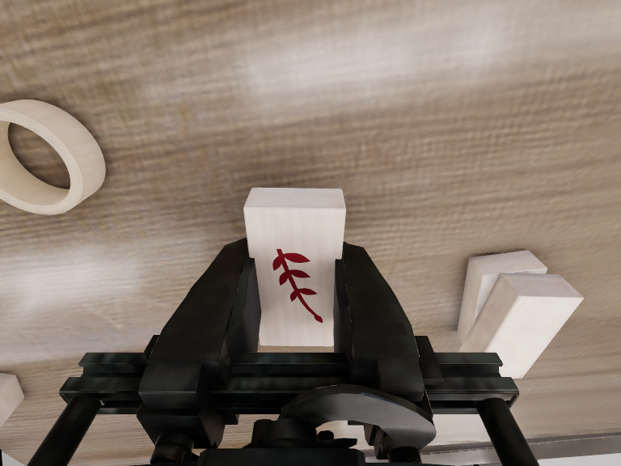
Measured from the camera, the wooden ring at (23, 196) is 119 millimeters away.
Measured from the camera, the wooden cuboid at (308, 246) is 89 millimeters away.
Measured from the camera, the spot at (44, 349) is 194 millimeters away.
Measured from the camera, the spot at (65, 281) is 162 millimeters away.
